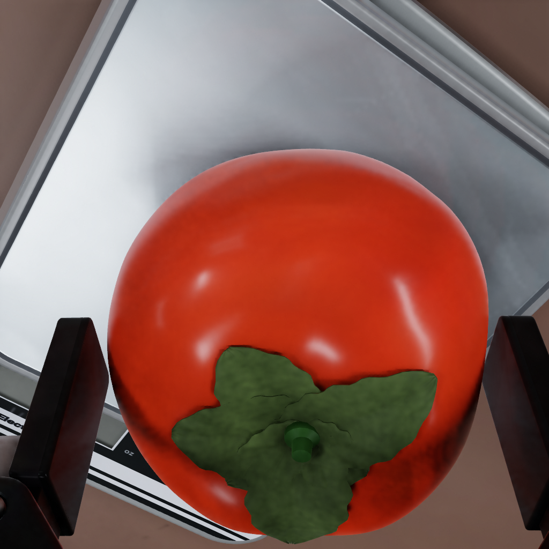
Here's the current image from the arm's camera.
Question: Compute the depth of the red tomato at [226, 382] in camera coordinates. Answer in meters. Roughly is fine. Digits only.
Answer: 0.12

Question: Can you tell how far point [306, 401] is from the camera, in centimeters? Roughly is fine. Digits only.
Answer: 12

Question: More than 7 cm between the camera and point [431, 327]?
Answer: Yes.

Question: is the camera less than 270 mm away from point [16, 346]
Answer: Yes.

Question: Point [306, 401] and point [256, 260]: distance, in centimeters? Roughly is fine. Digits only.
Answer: 3

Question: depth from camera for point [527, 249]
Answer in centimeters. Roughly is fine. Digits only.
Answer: 18

